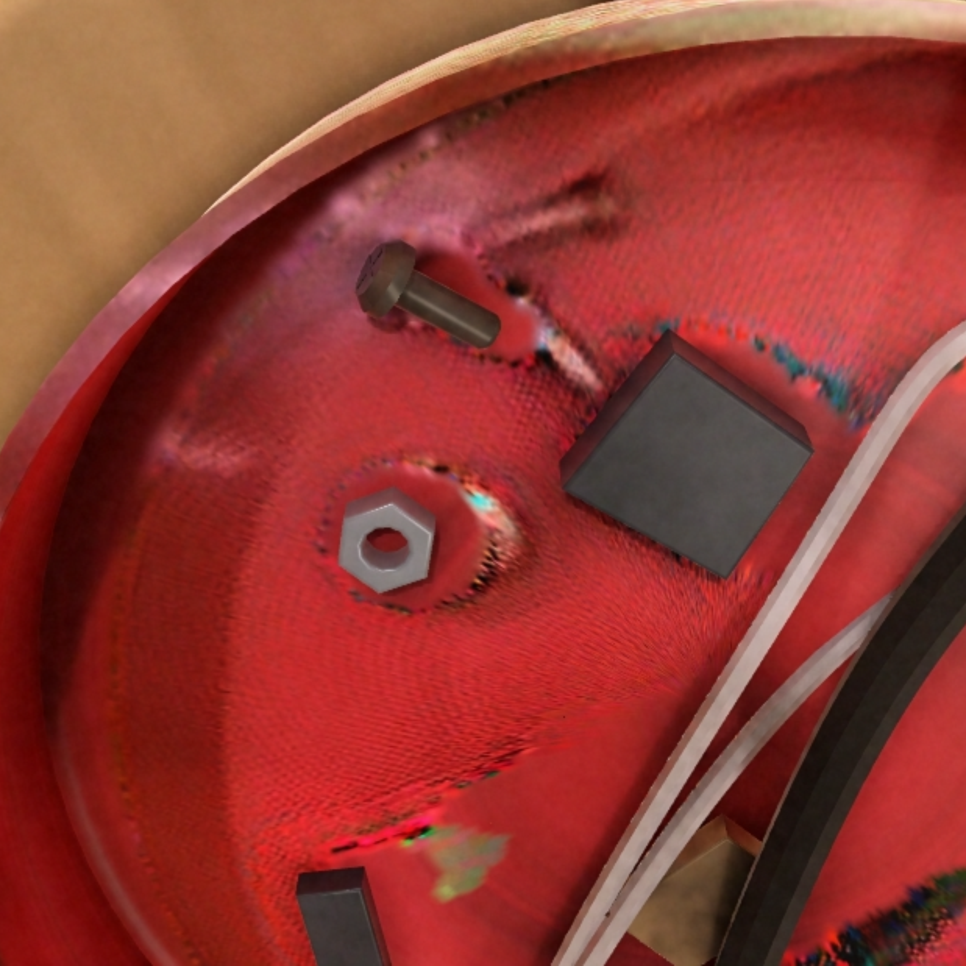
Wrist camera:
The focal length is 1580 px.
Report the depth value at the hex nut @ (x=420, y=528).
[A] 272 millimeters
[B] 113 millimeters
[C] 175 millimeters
[B]
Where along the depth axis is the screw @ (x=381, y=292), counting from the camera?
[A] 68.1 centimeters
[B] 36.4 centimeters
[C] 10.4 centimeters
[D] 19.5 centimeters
[C]
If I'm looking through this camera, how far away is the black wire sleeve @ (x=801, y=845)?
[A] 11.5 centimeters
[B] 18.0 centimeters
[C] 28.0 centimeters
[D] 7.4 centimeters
[A]
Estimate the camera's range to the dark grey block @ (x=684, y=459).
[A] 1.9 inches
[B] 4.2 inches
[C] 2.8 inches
[B]
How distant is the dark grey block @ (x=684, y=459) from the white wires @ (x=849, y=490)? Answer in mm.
12 millimeters.
